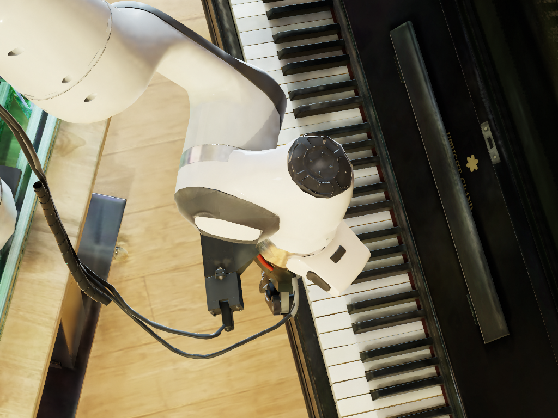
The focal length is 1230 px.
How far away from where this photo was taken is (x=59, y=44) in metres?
1.014

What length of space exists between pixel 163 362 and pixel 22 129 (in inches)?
55.10

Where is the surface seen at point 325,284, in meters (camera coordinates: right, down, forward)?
(0.050, 0.082, 1.328)

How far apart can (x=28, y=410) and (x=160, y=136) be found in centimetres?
105.1

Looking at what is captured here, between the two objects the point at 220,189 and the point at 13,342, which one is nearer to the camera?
the point at 220,189

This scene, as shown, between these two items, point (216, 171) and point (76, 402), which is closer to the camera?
point (216, 171)

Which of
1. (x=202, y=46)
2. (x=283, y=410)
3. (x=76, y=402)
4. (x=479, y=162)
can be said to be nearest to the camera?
(x=202, y=46)

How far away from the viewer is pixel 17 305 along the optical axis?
166.6cm

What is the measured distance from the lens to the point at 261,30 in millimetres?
1839

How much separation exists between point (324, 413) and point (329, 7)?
615 millimetres

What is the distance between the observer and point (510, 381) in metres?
1.560

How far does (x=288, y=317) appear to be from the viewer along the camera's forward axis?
134.2 centimetres

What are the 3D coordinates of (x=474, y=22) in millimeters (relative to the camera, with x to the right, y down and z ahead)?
(270, -258, 1694)

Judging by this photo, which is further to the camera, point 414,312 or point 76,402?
point 76,402

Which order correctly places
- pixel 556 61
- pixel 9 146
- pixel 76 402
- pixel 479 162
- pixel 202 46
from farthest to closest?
pixel 76 402 → pixel 9 146 → pixel 479 162 → pixel 556 61 → pixel 202 46

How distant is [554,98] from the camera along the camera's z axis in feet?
4.892

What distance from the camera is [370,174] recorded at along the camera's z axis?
1.778 metres

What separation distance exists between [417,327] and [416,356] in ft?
0.138

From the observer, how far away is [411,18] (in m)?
1.712

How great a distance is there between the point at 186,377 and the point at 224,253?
1.112 m

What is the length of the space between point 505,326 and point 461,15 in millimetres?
413

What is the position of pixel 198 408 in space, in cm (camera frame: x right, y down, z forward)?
(-15.8, 38.9, 239.2)

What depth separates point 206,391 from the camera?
2.405m
